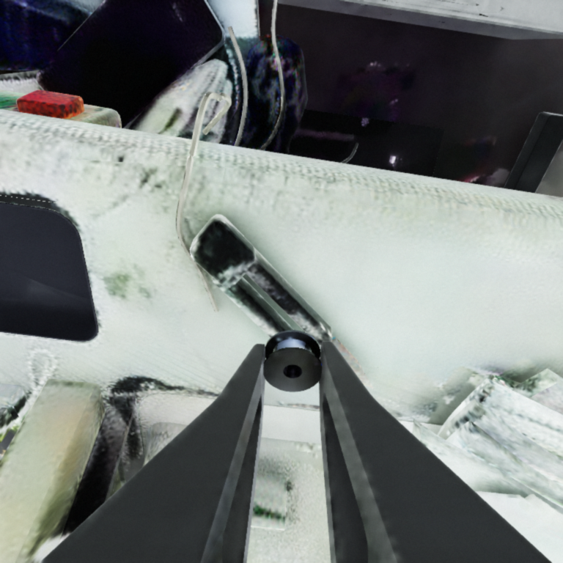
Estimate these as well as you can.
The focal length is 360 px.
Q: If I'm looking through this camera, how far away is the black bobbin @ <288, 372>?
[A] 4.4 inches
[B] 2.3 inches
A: [A] 4.4 inches
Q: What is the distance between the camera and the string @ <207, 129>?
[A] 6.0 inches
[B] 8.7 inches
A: [A] 6.0 inches
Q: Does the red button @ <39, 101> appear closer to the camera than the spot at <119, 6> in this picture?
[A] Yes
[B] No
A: [A] Yes
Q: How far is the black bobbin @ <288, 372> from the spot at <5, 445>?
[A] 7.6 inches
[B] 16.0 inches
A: [A] 7.6 inches
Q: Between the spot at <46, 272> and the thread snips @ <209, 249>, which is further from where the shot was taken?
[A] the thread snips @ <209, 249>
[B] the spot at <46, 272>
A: [B] the spot at <46, 272>
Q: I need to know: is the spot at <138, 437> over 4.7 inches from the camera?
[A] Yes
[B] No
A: [A] Yes
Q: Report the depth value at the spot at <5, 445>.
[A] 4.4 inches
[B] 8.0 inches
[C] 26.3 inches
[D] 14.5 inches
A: [B] 8.0 inches
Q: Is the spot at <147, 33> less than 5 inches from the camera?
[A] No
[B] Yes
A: [A] No
